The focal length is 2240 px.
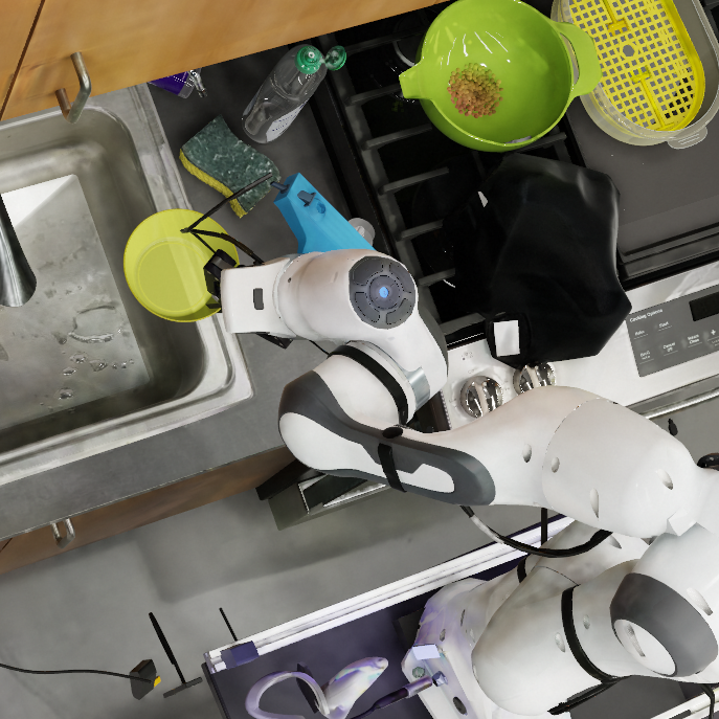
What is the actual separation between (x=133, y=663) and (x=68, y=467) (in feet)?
2.968

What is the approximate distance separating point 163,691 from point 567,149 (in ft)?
3.702

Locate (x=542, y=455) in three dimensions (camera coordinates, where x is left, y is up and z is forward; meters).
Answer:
(-0.160, -0.084, 1.957)

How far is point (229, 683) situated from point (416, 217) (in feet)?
1.977

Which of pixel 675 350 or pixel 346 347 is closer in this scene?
pixel 346 347

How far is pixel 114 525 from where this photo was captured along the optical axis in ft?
10.404

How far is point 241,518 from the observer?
3478mm

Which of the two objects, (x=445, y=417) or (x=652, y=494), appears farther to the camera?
(x=445, y=417)

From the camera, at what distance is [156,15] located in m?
1.939

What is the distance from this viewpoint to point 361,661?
2.391 m

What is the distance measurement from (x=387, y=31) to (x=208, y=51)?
2.079 ft

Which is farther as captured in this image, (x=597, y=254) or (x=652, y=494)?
(x=597, y=254)

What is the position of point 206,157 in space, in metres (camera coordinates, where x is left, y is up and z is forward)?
(0.181, 0.239, 2.645)

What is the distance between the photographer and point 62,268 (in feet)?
8.945

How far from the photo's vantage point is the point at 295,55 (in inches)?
98.33

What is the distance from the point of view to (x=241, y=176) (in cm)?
264.9

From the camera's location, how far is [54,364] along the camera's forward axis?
8.850ft
